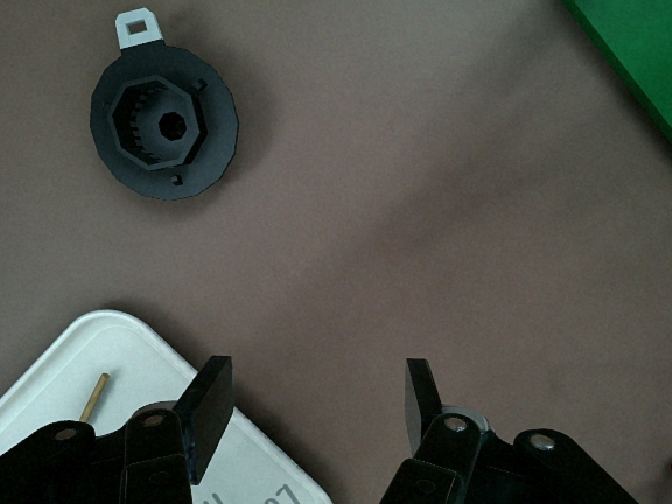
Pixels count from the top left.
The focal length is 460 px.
deeper object, pixel [425, 92] vs pixel [35, 433] - Pixel [425, 92].
depth to the black round insert @ [139, 138] - 10.1 inches.
pixel [322, 86] → the black round insert @ [139, 138] length - 4.2 inches.
distance camera to pixel [322, 86] - 10.3 inches.
pixel [235, 210] camera distance - 11.0 inches.
pixel [396, 61] depth - 10.1 inches.
camera range to pixel [516, 125] - 10.2 inches.
straight-line distance pixel [396, 61] to pixel [516, 125] - 3.0 inches.
